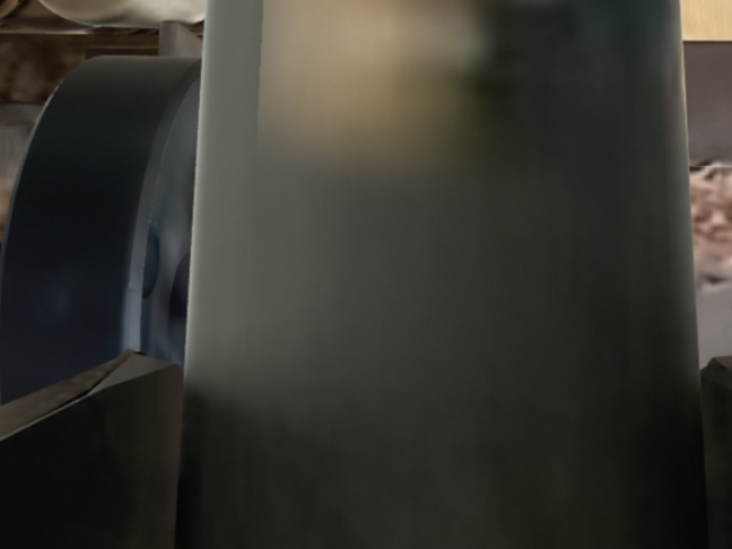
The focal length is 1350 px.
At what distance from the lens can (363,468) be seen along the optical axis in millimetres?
103

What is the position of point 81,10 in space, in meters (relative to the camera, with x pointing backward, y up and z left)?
(-0.386, 0.075, 0.080)

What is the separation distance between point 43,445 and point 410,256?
0.03m

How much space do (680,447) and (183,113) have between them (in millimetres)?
157

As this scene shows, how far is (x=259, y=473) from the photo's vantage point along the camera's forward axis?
0.11 m

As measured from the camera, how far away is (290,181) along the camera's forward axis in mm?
109

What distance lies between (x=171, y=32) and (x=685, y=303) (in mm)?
285

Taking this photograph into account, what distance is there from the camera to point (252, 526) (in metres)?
0.11

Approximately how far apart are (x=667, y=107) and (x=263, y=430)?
0.04 metres

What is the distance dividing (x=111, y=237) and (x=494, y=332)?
0.12m

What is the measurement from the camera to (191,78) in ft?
0.75

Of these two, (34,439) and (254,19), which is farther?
(254,19)

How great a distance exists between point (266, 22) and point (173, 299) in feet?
0.44

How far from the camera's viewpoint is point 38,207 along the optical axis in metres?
0.21

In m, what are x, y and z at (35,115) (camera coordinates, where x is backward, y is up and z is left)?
(-0.392, 0.046, 0.095)

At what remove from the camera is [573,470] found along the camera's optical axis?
10.2 cm

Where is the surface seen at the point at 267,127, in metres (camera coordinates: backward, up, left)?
(-0.111, 0.012, 0.008)

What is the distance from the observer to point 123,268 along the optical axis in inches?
8.08

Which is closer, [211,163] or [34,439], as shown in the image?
[34,439]

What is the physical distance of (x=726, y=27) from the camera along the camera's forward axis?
738mm
